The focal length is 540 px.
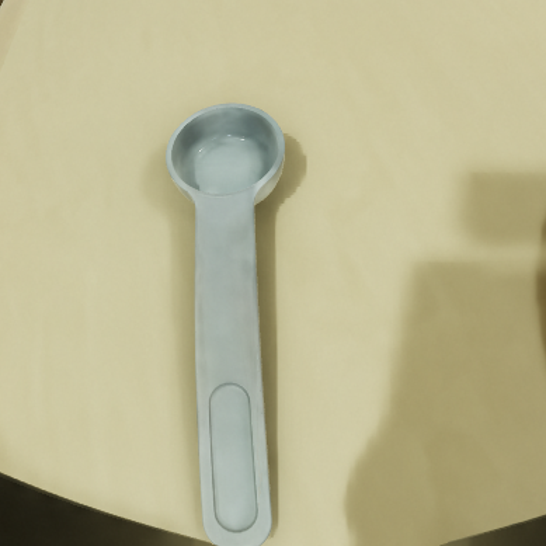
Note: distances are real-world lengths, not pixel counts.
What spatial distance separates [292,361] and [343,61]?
0.481ft

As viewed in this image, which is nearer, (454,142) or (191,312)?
(191,312)

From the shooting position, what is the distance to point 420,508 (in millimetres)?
135

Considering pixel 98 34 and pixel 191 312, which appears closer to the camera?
pixel 191 312

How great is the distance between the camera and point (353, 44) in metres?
0.24

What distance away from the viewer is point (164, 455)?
0.485ft

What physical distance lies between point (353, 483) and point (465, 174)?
4.78 inches

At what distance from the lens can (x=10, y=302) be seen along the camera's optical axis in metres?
0.18

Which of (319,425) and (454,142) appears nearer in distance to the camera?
(319,425)

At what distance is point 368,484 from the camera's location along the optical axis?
0.14 metres

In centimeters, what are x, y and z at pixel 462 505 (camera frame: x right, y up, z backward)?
(5.0, -6.6, -13.4)

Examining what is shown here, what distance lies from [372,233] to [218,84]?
0.10m

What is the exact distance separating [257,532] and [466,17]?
0.26m

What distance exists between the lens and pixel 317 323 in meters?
0.17

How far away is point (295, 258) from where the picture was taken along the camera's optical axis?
0.18 m

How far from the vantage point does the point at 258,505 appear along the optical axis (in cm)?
13.5

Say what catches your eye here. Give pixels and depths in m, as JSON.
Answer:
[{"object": "scoop", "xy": [221, 156], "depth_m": 0.199}]

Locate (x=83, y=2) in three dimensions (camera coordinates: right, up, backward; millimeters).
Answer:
(-118, 158, -281)
